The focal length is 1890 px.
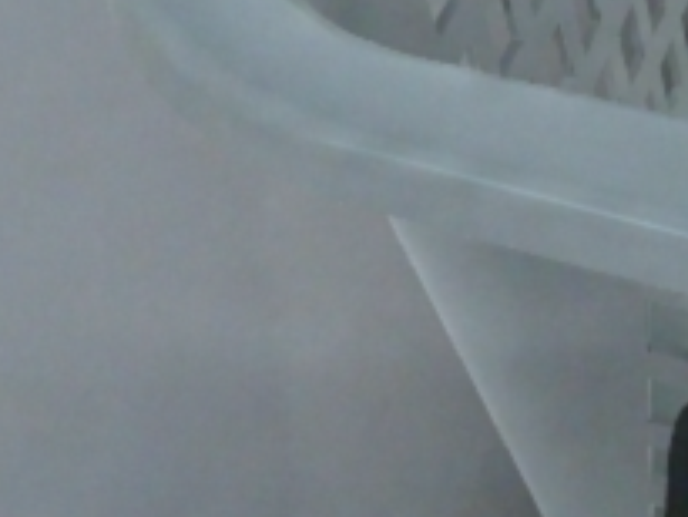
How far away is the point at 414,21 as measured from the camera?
183 mm

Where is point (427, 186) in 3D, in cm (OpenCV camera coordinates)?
(0.6, -0.5, 12.8)

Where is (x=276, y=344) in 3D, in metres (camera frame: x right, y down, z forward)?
(-0.009, 0.012, 0.257)

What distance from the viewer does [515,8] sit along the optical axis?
206mm

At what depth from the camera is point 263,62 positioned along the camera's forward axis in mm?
135

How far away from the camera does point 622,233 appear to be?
4.90 inches

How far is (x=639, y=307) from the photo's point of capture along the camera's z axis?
0.155 m

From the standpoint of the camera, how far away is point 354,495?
0.240 meters

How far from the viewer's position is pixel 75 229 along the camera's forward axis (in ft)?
0.897

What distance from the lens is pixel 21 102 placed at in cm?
29.3
